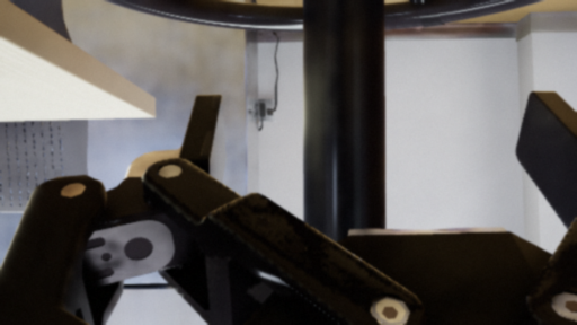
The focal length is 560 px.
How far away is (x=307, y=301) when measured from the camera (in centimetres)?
8.1

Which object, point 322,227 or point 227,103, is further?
point 227,103

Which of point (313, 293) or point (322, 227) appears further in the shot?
point (322, 227)

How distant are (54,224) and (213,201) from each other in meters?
0.03

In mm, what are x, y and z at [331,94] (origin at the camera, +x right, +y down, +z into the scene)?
(19, -30, 242)

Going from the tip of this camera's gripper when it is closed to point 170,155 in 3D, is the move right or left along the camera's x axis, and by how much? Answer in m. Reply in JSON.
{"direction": "left", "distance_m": 0.051}

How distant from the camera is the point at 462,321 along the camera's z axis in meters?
0.08

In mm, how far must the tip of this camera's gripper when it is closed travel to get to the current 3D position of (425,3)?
246

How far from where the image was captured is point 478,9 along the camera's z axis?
369mm

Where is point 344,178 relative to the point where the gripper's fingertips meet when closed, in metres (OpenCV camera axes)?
(0.000, 0.025, 0.067)

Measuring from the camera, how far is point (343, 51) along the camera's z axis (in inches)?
9.48

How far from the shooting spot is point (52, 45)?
435 millimetres

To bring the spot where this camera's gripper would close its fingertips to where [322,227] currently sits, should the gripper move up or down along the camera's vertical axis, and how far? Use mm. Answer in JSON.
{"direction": "down", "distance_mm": 46}

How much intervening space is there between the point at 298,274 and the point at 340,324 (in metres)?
0.01

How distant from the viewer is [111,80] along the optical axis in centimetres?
57.8

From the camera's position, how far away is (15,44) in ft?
1.23

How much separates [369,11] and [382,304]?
0.19 meters

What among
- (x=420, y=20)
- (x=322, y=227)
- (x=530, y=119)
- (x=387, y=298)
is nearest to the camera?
(x=387, y=298)

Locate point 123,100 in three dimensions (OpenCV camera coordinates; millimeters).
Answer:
(-184, -69, 623)

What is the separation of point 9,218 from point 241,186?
0.75 metres

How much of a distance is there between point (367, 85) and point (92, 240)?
15.9 centimetres

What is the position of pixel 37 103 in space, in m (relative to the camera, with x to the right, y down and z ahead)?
(-0.280, -0.066, 0.622)

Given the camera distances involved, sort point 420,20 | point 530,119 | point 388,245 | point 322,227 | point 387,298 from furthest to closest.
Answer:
point 420,20
point 322,227
point 530,119
point 388,245
point 387,298

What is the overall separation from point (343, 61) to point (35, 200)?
0.16 metres

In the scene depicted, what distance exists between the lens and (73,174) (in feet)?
3.13

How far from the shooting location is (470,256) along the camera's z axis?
9.6 cm
